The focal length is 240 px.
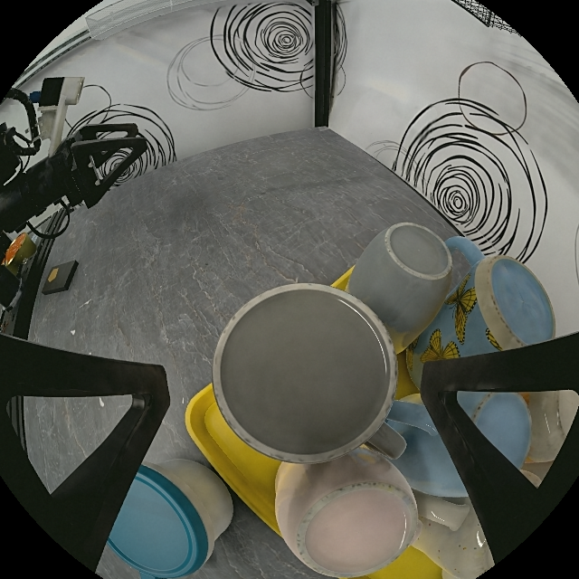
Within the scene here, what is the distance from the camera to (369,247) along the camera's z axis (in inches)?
6.05

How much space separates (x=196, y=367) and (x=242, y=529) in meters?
0.157

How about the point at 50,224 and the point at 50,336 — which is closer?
the point at 50,336

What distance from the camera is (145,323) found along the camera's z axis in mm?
228

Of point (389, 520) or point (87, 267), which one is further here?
point (87, 267)

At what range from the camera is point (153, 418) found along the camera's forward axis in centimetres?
6.0

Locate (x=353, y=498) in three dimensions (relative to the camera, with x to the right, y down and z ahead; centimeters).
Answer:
(2.6, 8.5, 6.8)

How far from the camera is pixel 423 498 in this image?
0.089 m

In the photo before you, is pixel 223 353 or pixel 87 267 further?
pixel 87 267

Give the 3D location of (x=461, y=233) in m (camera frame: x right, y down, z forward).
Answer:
(0.291, -0.094, 0.319)

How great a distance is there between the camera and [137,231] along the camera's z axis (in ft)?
1.027

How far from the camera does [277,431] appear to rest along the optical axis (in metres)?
0.076

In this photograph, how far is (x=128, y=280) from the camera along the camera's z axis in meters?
0.262

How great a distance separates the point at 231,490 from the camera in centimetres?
14.2

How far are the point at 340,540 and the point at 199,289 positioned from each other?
250mm

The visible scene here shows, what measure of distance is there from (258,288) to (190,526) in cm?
21.8

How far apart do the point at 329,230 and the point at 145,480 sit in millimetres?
307
